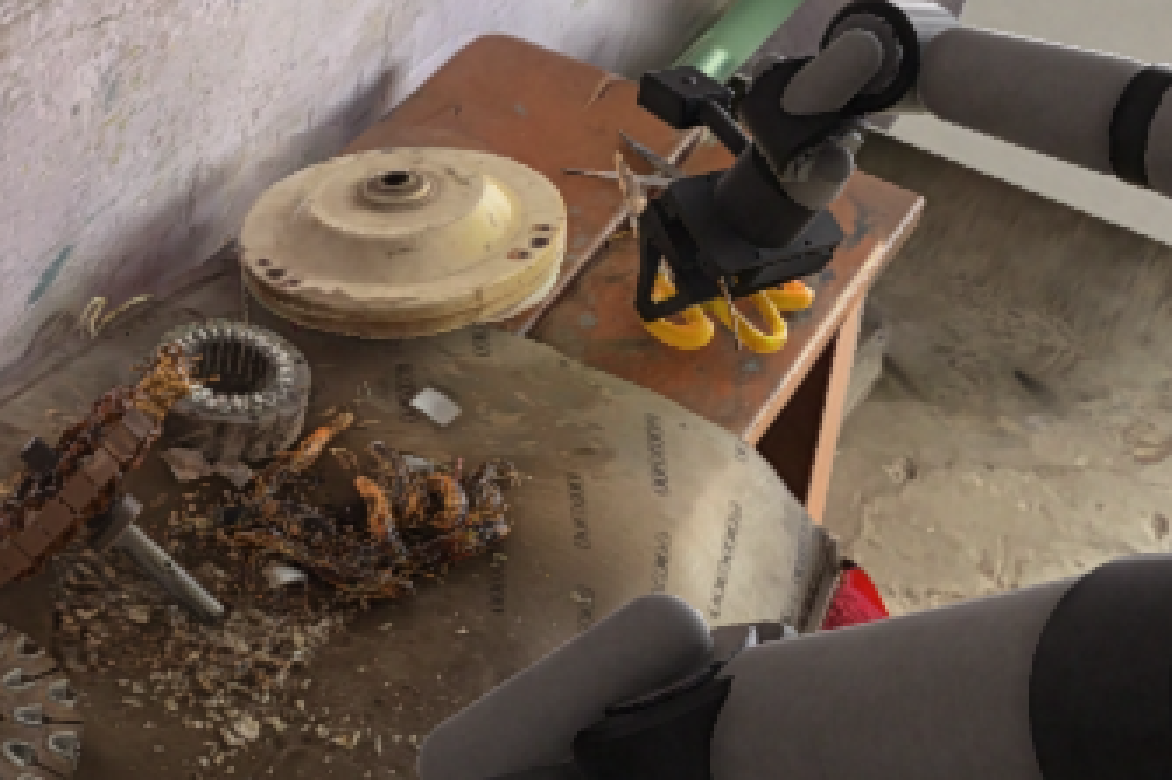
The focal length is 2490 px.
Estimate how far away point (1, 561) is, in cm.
123.3
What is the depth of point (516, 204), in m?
1.528
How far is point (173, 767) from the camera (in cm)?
120.8
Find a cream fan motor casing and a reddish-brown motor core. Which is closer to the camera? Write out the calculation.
Cream fan motor casing: pixel (320, 229), depth: about 149.7 cm
Reddish-brown motor core: pixel (120, 424), depth: about 123.5 cm
Compare the depths: 123.5 < 149.7
Closer to the camera: reddish-brown motor core
